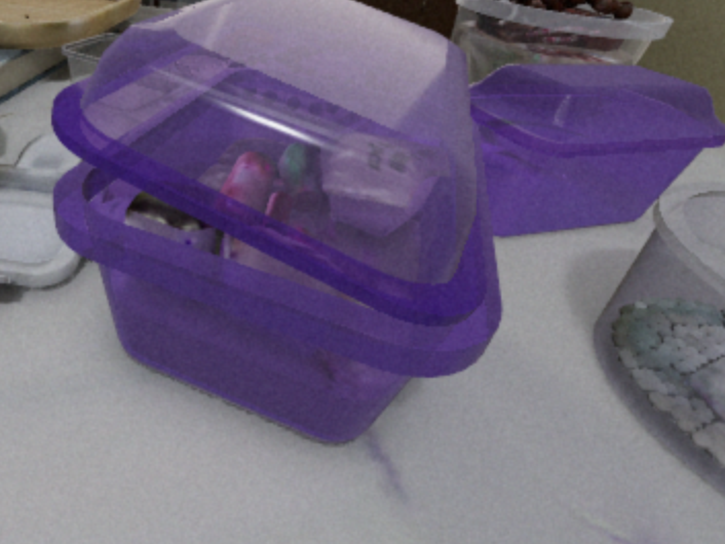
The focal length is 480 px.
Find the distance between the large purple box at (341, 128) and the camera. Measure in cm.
8.6

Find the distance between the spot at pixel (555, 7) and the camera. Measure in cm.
40.2

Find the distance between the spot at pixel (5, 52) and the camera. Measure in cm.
22.8

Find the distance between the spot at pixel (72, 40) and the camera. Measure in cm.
25.4

